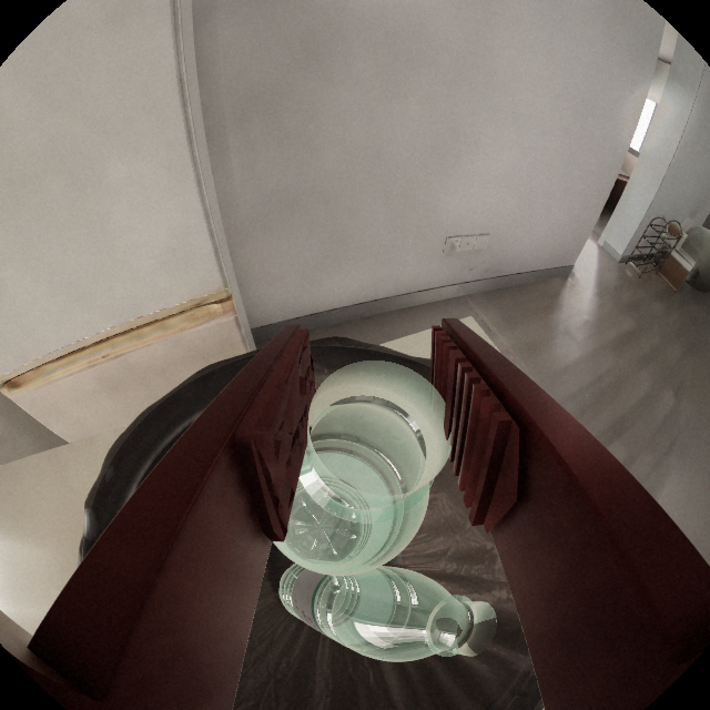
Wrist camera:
From the look of it, the spot at pixel [132, 259] is 317 mm from the camera.
The estimated depth of the clear bottle near [365, 520] from the camera is 59 mm.
Comparing the spot at pixel [142, 291] and the spot at pixel [445, 242], the more distant object is the spot at pixel [445, 242].
Along the camera's viewing axis, the spot at pixel [427, 322] is 1540 mm out.
The depth of the spot at pixel [327, 292] is 1344 mm.
